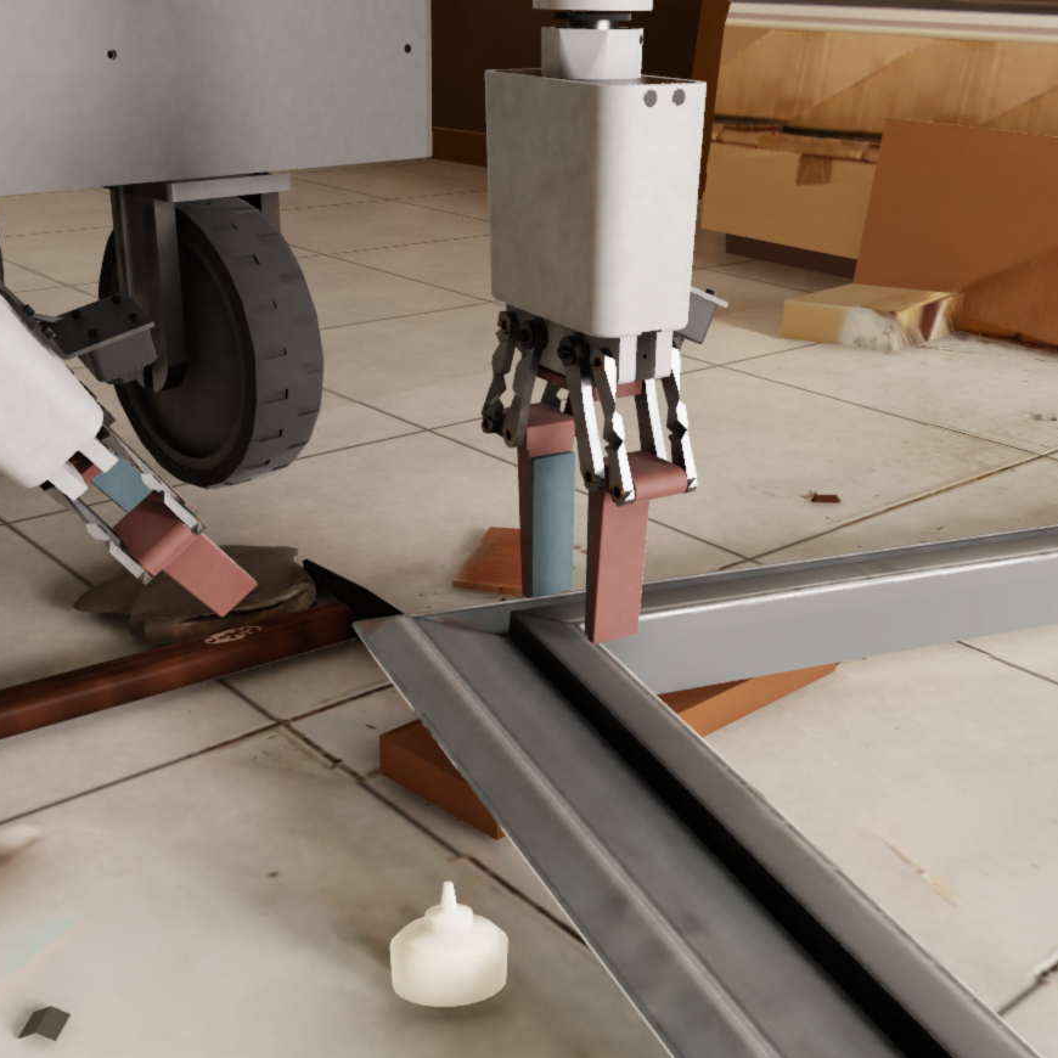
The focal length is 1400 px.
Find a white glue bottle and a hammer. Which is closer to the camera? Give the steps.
White glue bottle: pixel (468, 949), depth ≈ 42.0 cm
Hammer: pixel (185, 669), depth ≈ 62.2 cm
Comparison: 42.0 < 62.2
Answer: white glue bottle
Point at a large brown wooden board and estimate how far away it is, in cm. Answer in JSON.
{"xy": [1048, 224], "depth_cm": 121.7}
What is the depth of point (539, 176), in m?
0.479
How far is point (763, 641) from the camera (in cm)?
60.3
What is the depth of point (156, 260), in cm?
74.5
